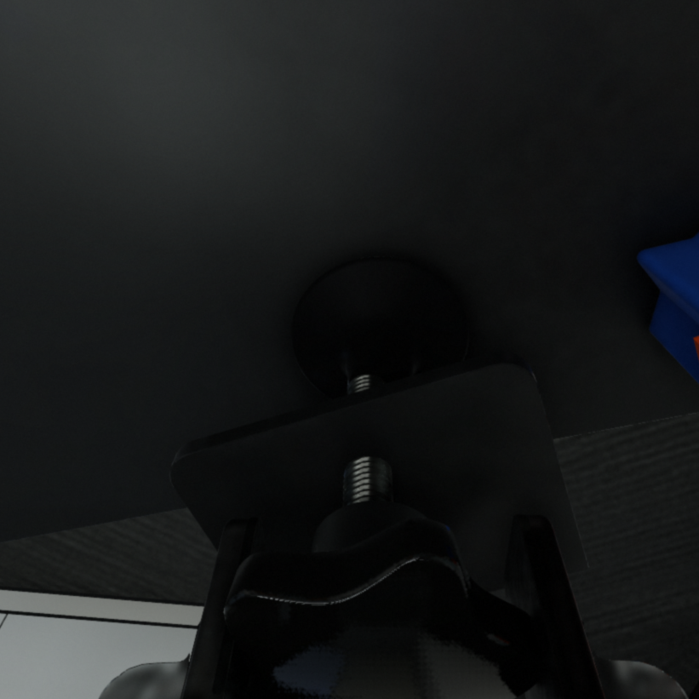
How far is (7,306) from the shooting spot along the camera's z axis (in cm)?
17.5

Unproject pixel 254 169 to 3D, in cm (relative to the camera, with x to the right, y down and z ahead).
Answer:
(-2.3, -4.3, 15.4)

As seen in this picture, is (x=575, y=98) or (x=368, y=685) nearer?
(x=368, y=685)

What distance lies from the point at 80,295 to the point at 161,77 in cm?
6.2

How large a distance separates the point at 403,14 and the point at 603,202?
65mm

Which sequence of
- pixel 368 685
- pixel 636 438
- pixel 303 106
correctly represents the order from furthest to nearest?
1. pixel 636 438
2. pixel 303 106
3. pixel 368 685

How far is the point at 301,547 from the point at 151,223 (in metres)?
0.087

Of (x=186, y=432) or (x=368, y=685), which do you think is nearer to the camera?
(x=368, y=685)

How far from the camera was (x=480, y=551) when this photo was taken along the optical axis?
143 mm

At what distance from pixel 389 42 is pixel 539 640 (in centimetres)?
12.1

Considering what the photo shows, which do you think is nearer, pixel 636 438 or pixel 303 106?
pixel 303 106

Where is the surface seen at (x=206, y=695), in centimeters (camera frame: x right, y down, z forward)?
(-2.0, 4.9, 9.2)

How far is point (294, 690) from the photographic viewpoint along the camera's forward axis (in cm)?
10.1

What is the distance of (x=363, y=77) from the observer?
143mm

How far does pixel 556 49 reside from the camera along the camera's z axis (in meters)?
0.139

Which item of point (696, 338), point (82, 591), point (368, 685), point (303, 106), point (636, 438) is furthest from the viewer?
point (82, 591)

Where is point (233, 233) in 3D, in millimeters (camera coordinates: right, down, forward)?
(-29, -29, 163)

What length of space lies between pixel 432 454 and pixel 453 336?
4.7 cm

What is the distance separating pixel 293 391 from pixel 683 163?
117 mm

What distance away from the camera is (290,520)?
0.462 ft

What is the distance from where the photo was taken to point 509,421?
4.92 inches

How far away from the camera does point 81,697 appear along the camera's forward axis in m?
1.234

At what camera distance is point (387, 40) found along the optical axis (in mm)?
139
